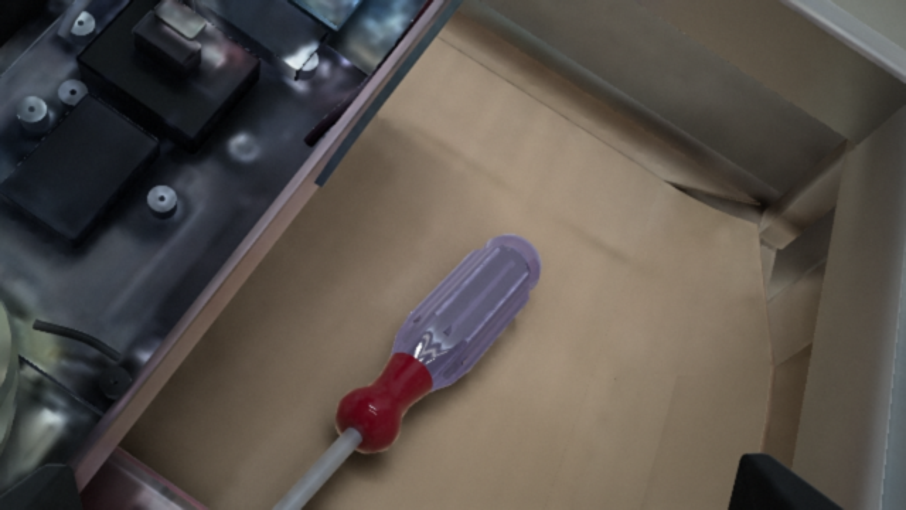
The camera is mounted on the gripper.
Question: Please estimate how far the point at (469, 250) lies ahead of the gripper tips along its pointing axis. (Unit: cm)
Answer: roughly 20.9 centimetres

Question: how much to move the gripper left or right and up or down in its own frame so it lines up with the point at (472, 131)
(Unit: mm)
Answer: right by 20 millimetres, down by 71 millimetres

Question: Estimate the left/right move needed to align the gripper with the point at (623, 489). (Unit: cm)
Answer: right by 6.2 centimetres

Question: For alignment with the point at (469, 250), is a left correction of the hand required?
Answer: nope

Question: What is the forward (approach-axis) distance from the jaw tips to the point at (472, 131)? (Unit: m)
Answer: roughly 0.260 metres

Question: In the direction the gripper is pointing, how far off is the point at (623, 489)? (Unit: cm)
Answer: roughly 13.7 centimetres

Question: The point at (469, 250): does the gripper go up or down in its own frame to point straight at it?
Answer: down

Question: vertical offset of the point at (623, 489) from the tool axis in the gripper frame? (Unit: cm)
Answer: down by 13.8 centimetres

